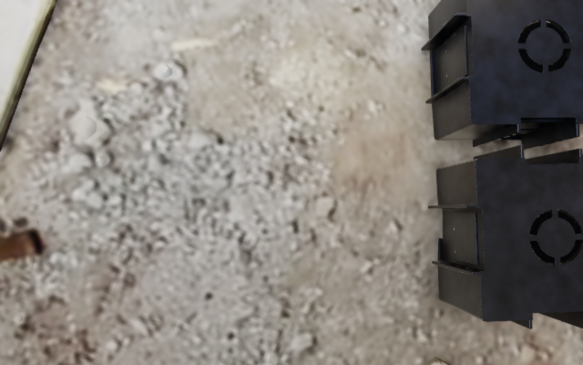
Looking through the camera, the black plastic electrical box at column 510, row 193 is about 198mm away.
Looking through the camera, the point at column 545, row 283 is about 197mm away.
Looking through the camera, the point at column 534, row 109 is about 201mm away.
Looking through the camera, the point at column 441, row 296 is about 237mm away.
Looking through the camera, the point at column 444, row 251 is about 238mm away.
Looking through the camera, the point at column 20, row 95 is about 249mm away.
Relative to the camera, the point at column 513, row 313 sits at a depth of 196mm.
In camera coordinates, the point at column 481, row 80 has a depth of 201mm.
